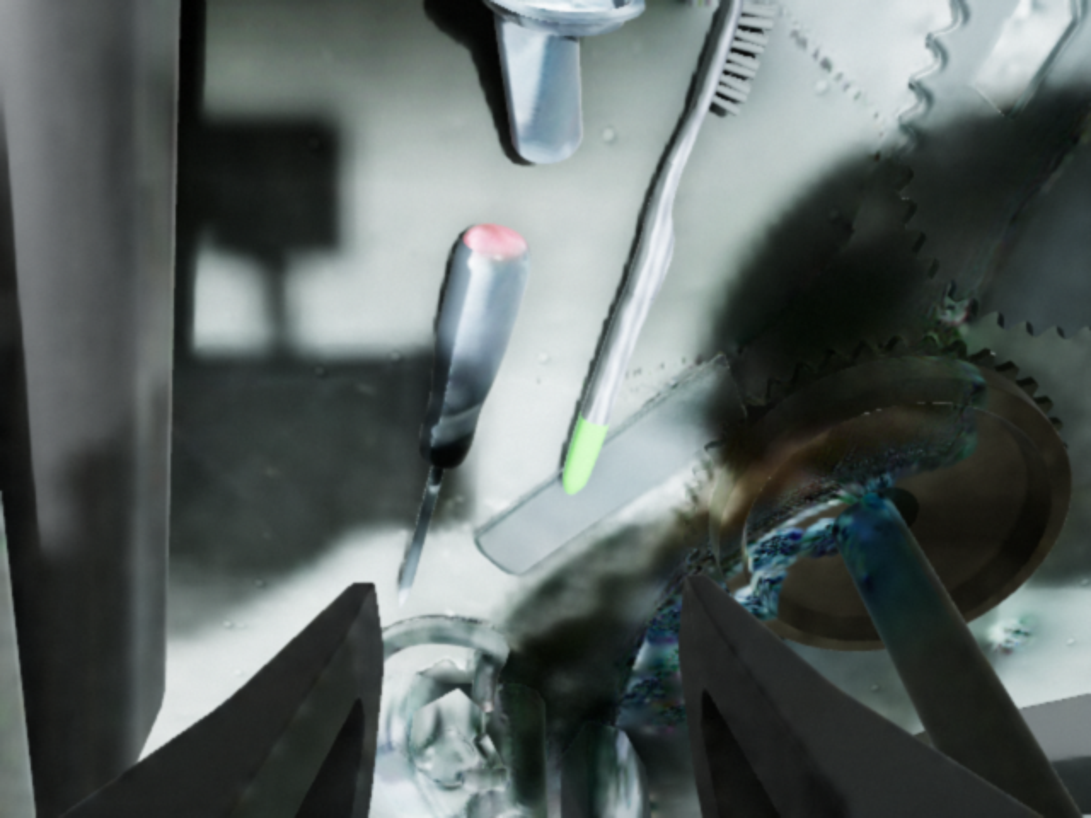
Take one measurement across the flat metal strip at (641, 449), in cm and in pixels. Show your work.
Real span ≈ 12.7 cm
Edge pixels: (490, 562), (734, 381)
Span in pixels = √((734 - 490)² + (562 - 381)²) = 304 px
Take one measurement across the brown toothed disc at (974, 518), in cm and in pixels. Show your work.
Real span ≈ 10.6 cm
Edge pixels: (880, 650), (1048, 417)
Span in pixels = √((1048 - 880)² + (650 - 417)²) = 287 px
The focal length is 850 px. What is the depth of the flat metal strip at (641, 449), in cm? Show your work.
Depth = focal length × real span / span in pixels = 850 × 12.7 / 304 = 35.5 cm
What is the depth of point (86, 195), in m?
0.168
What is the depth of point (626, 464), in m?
0.337
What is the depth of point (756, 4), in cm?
24.9
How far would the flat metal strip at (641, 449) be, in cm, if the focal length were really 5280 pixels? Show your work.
Depth = focal length × real span / span in pixels = 5280 × 12.7 / 304 = 220.6 cm
